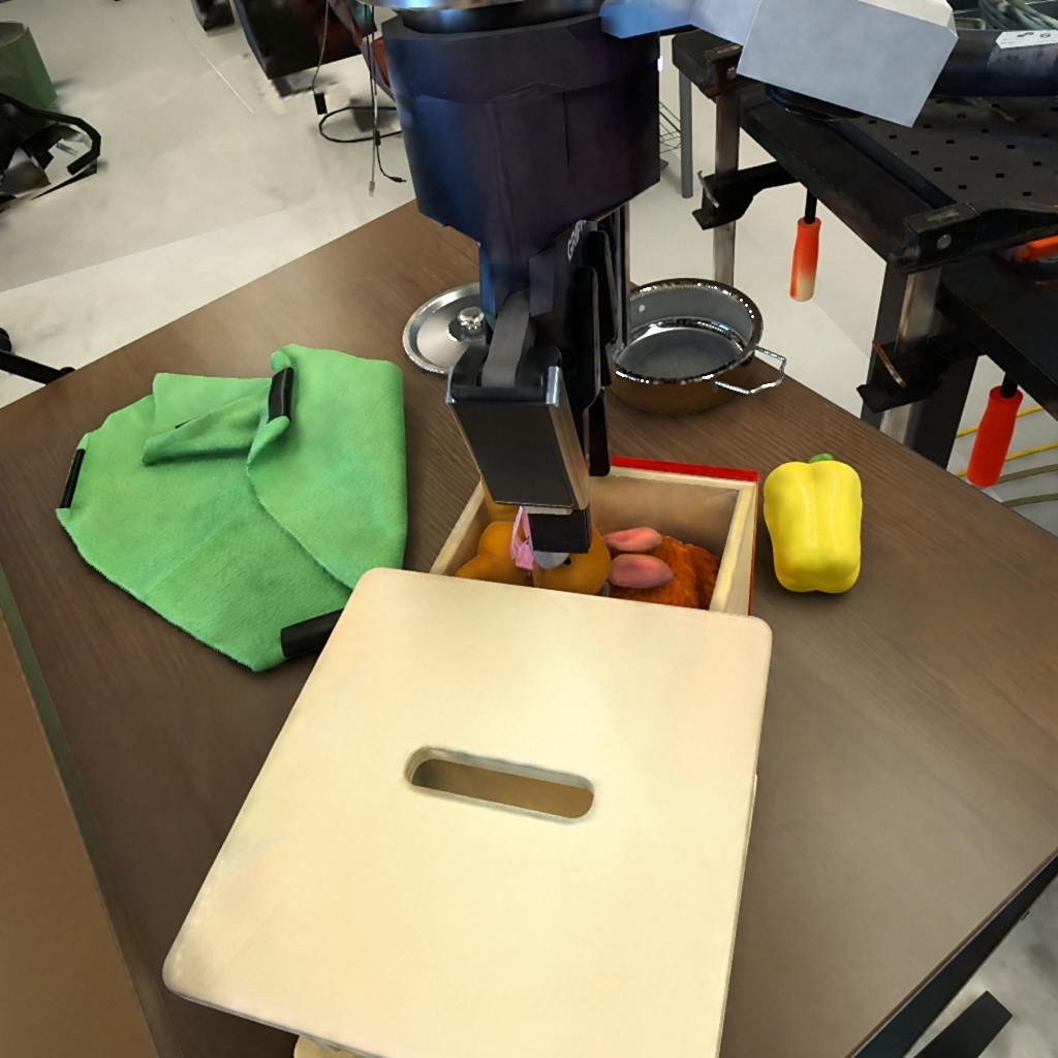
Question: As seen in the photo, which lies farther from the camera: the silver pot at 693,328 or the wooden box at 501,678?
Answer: silver pot

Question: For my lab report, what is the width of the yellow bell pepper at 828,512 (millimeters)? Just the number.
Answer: 45

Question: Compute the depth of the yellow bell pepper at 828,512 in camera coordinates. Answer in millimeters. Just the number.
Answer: 404

